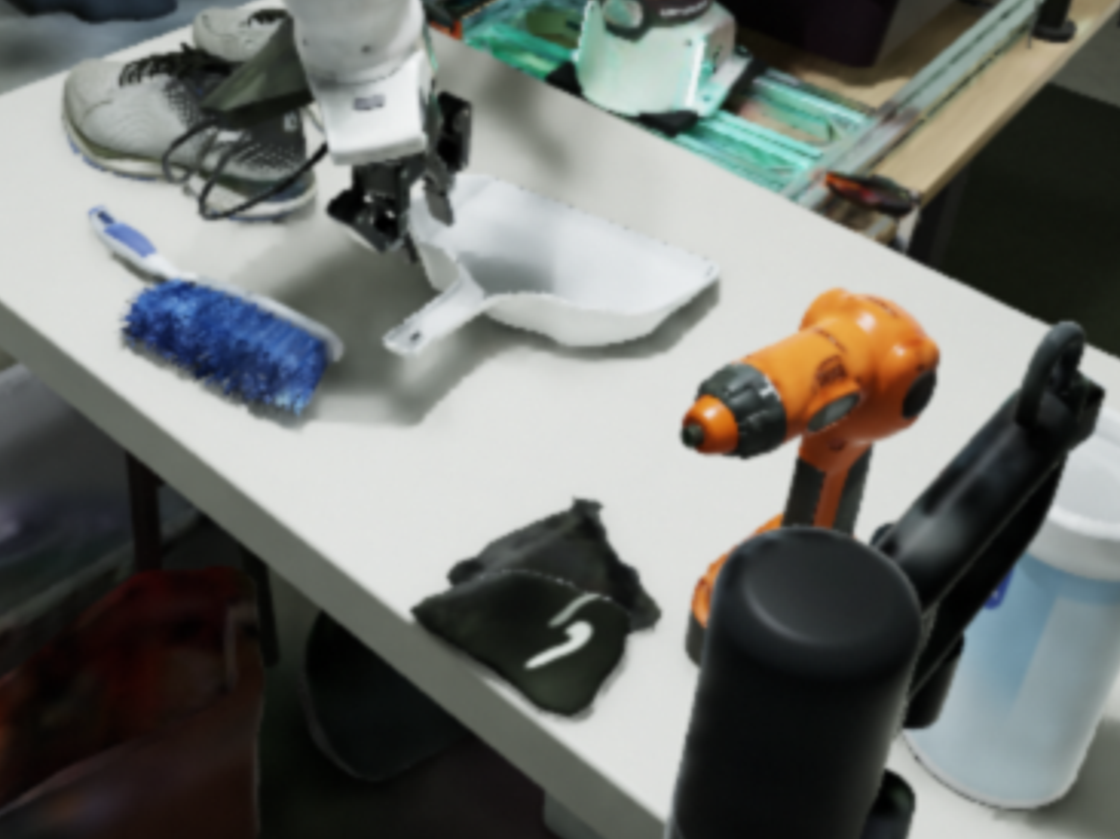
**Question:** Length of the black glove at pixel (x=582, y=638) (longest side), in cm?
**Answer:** 10.6

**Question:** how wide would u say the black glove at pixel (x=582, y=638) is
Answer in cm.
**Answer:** 7.1

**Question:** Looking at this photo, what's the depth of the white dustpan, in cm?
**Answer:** 133.2

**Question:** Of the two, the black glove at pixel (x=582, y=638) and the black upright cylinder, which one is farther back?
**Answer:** black glove

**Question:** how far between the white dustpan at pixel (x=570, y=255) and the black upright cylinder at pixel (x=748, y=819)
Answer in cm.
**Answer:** 72.6

